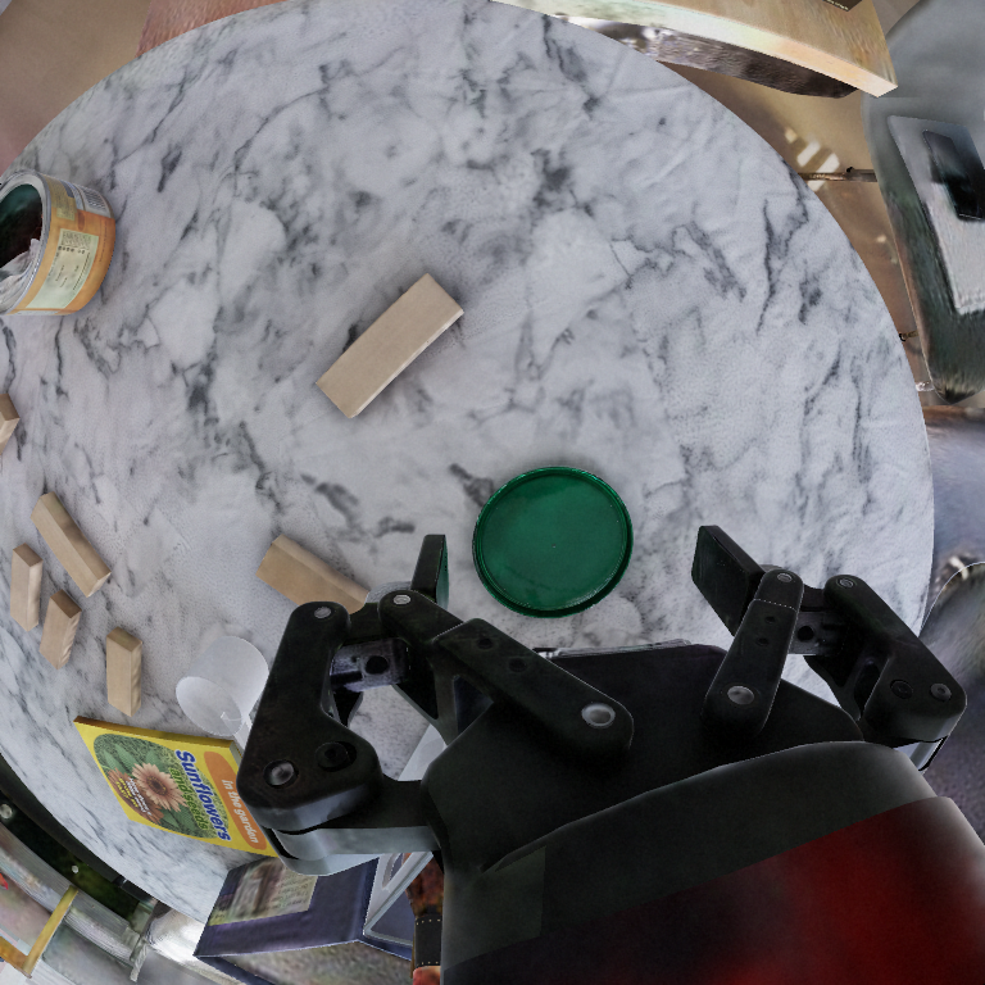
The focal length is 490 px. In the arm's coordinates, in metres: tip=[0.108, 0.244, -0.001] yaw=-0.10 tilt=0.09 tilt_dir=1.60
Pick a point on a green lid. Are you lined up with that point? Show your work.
Green lid: at (536, 544)
Spot straight below the gripper: (543, 481)
Gap right in the image ≈ -0.004 m
Gap up in the image ≈ -0.035 m
Image right, in the arm's axes = (cos(yaw), sin(yaw)) = (cos(-0.10), sin(-0.10)) = (0.995, -0.100)
Image up, in the arm's axes = (-sin(yaw), cos(yaw)) = (0.100, 0.995)
Move = gap right × image right + gap up × image up = -0.004 × (0.995, -0.100) + (-0.035) × (0.100, 0.995) = (-0.007, -0.034) m
Goal = tip + move = (0.108, 0.244) + (-0.007, -0.034) = (0.101, 0.210) m
Distance to move = √((-0.007)² + (-0.034)²) = 0.035 m
Lined up (within 0.02 m)? 0.035 ≥ 0.02, so no
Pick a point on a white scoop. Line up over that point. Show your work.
White scoop: at (210, 688)
Spot straight below the gripper: (543, 481)
Gap right in the image ≈ -0.216 m
Gap up in the image ≈ -0.132 m
Image right, in the arm's axes = (cos(yaw), sin(yaw)) = (cos(-0.10), sin(-0.10)) = (0.995, -0.100)
Image up, in the arm's axes = (-sin(yaw), cos(yaw)) = (0.100, 0.995)
Move = gap right × image right + gap up × image up = -0.216 × (0.995, -0.100) + (-0.132) × (0.100, 0.995) = (-0.228, -0.110) m
Goal = tip + move = (0.108, 0.244) + (-0.228, -0.110) = (-0.120, 0.134) m
Distance to move = √((-0.228)² + (-0.110)²) = 0.253 m
Lined up before moving (within 0.02 m)? 0.253 ≥ 0.02, so no
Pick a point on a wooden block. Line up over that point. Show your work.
Wooden block: at (58, 538)
Spot straight below the gripper: (543, 481)
Gap right in the image ≈ -0.324 m
Gap up in the image ≈ -0.027 m
Image right, in the arm's axes = (cos(yaw), sin(yaw)) = (cos(-0.10), sin(-0.10)) = (0.995, -0.100)
Image up, in the arm's axes = (-sin(yaw), cos(yaw)) = (0.100, 0.995)
Move = gap right × image right + gap up × image up = -0.324 × (0.995, -0.100) + (-0.027) × (0.100, 0.995) = (-0.325, 0.006) m
Goal = tip + move = (0.108, 0.244) + (-0.325, 0.006) = (-0.217, 0.250) m
Distance to move = √((-0.325)² + 0.006²) = 0.325 m
Lined up before moving (within 0.02 m)? 0.325 ≥ 0.02, so no
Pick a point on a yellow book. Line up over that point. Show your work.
Yellow book: at (146, 763)
Spot straight below the gripper: (543, 481)
Gap right in the image ≈ -0.331 m
Gap up in the image ≈ -0.240 m
Image right, in the arm's axes = (cos(yaw), sin(yaw)) = (cos(-0.10), sin(-0.10)) = (0.995, -0.100)
Image up, in the arm's axes = (-sin(yaw), cos(yaw)) = (0.100, 0.995)
Move = gap right × image right + gap up × image up = -0.331 × (0.995, -0.100) + (-0.240) × (0.100, 0.995) = (-0.353, -0.206) m
Goal = tip + move = (0.108, 0.244) + (-0.353, -0.206) = (-0.245, 0.038) m
Distance to move = √((-0.353)² + (-0.206)²) = 0.409 m
Lined up before moving (within 0.02 m)? 0.409 ≥ 0.02, so no
